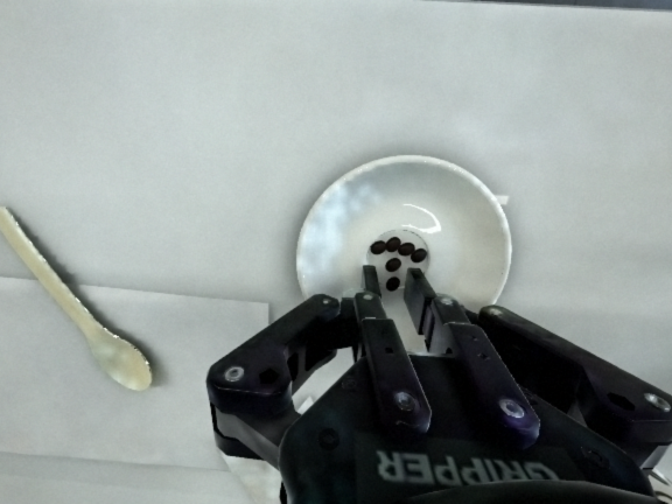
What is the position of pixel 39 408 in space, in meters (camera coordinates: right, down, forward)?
(-0.248, 0.132, 0.232)

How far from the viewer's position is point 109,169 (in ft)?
0.538

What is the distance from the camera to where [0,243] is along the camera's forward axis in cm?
18.5

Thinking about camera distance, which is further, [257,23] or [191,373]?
[191,373]

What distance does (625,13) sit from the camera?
4.94 inches

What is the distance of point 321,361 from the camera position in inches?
4.52

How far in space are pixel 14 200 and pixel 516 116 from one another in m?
0.301

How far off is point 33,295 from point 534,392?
0.988ft

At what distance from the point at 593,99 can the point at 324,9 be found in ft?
0.466

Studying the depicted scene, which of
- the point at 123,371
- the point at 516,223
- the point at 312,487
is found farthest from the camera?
the point at 123,371

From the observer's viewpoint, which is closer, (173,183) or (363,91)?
(363,91)

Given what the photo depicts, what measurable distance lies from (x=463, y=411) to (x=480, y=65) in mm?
154

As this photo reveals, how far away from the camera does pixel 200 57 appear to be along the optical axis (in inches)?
5.59

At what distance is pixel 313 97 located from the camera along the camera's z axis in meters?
0.145

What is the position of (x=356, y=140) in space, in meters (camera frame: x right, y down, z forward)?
(0.012, -0.061, 0.151)

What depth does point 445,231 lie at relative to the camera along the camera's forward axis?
159mm

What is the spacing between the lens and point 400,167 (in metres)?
0.139
